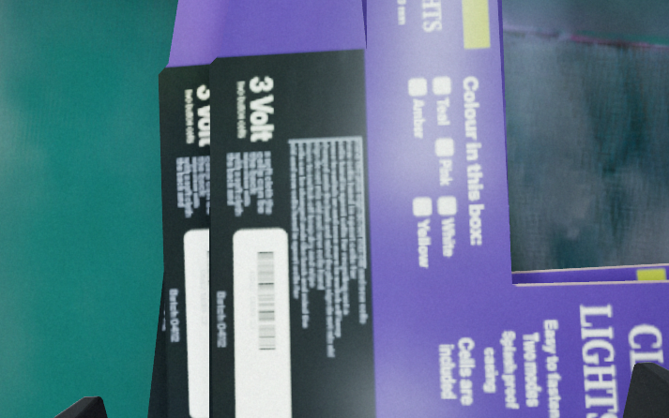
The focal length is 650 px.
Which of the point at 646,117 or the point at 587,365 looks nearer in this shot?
the point at 587,365

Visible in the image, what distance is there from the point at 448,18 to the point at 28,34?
0.168 metres

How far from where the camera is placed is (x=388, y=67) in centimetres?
16.9

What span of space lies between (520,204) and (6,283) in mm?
197

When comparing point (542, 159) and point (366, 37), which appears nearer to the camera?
point (366, 37)

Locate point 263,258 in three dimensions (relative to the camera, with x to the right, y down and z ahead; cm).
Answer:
(-1.8, 1.3, 16.7)

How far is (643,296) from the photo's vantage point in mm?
157

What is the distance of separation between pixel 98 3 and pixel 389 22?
13.5cm

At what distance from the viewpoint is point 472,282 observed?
161mm

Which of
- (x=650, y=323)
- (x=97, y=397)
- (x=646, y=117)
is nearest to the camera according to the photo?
(x=97, y=397)

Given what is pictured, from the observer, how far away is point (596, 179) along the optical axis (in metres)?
0.242

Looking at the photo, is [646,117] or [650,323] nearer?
[650,323]

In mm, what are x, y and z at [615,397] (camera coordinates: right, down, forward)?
(67, 45, 155)

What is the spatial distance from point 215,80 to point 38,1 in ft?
0.398

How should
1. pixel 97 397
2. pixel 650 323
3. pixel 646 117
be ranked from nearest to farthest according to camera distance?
1. pixel 97 397
2. pixel 650 323
3. pixel 646 117

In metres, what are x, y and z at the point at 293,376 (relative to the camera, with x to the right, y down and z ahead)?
(-0.010, 0.042, 0.164)

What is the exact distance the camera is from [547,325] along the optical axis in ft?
0.519

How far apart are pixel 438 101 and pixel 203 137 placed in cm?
6.5

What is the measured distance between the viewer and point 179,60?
18.3 cm

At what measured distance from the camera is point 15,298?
9.77 inches

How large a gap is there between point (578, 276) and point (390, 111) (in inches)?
2.56

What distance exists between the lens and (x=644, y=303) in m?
0.156

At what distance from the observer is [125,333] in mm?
246
